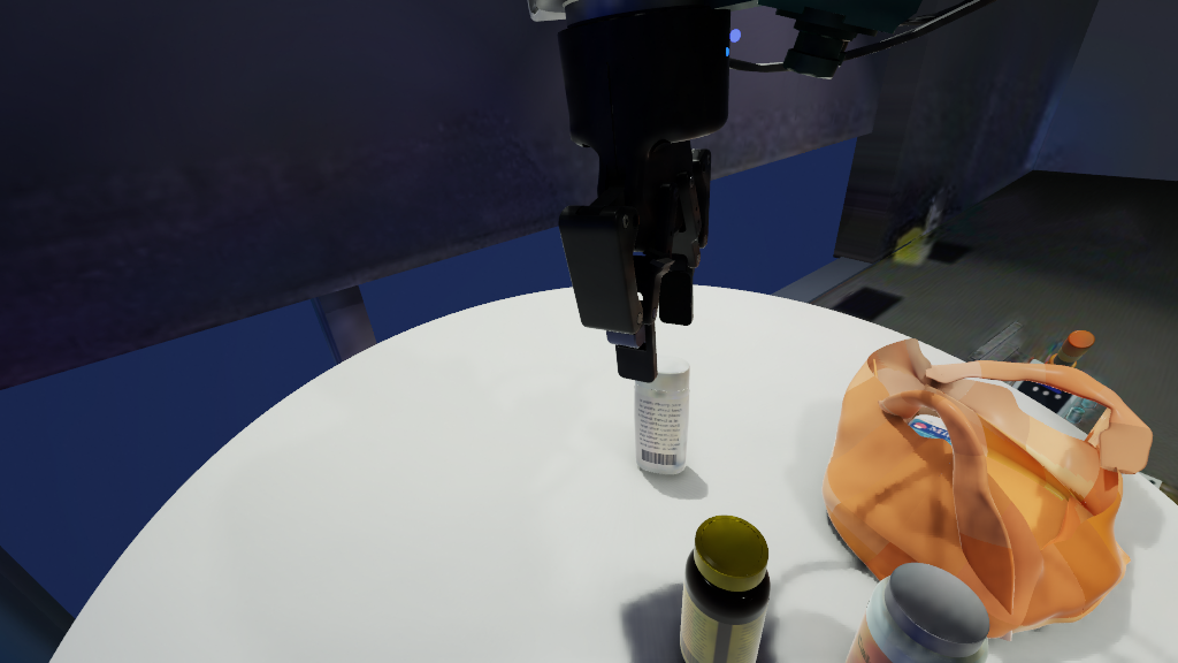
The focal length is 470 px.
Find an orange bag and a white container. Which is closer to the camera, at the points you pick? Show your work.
Orange bag: at (1070, 563), depth ~ 29.7 cm
White container: at (664, 441), depth ~ 42.3 cm
Depths: 29.7 < 42.3
Closer to the camera: orange bag
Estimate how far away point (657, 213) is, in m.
0.222
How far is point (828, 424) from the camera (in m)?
0.495
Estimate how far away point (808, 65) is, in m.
0.152
